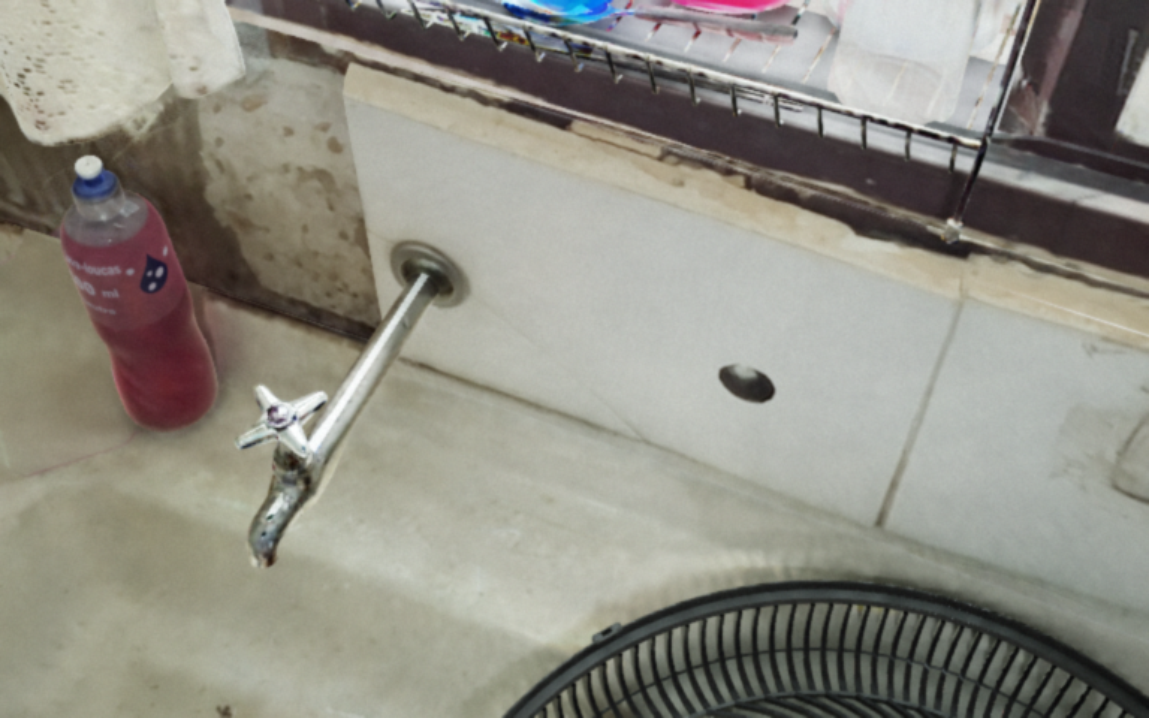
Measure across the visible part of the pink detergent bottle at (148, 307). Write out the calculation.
Real size ~ 6.4 cm
Opposite edges: (94, 328), (189, 292)
Size in the image = sqrt((189 - 94)**2 + (328 - 292)**2) = 102 px
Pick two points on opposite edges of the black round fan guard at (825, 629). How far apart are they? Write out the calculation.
Real size ~ 8.1 cm
Opposite edges: (825, 579), (825, 711)
Size in the image = 711 - 579 = 132 px
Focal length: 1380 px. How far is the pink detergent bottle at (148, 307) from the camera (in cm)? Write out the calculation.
Depth = focal length * real size / size in the image = 1380 * 6.4 / 102 = 86.6 cm
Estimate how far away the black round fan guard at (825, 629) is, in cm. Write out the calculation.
Depth = focal length * real size / size in the image = 1380 * 8.1 / 132 = 84.7 cm
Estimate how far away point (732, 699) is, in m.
0.85
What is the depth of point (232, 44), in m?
0.66
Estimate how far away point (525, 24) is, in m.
0.64
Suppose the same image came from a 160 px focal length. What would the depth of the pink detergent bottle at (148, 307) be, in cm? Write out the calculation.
Depth = focal length * real size / size in the image = 160 * 6.4 / 102 = 10.0 cm
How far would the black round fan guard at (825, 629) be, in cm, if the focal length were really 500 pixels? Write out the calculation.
Depth = focal length * real size / size in the image = 500 * 8.1 / 132 = 30.7 cm
